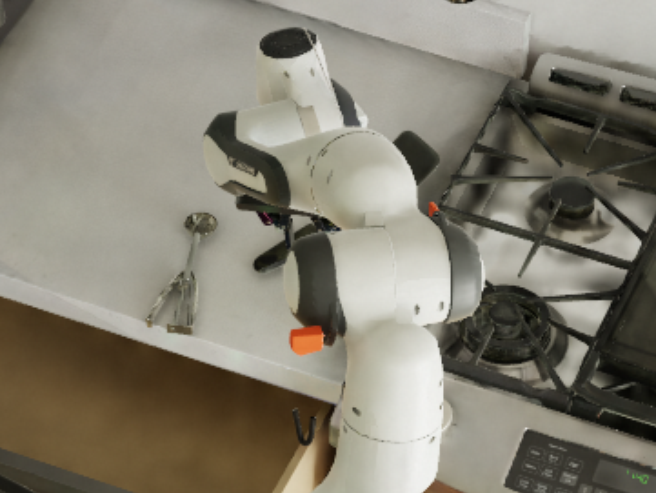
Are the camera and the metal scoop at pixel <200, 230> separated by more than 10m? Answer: nope
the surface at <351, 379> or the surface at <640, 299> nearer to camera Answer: the surface at <351, 379>
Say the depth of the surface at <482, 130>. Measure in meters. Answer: 4.67m
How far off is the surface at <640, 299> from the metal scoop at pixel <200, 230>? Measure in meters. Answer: 0.58m
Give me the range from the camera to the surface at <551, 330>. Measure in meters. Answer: 4.50m
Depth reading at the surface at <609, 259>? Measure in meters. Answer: 4.50m
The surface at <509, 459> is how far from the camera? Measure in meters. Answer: 4.30m
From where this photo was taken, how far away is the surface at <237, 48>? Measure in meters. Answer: 4.84m
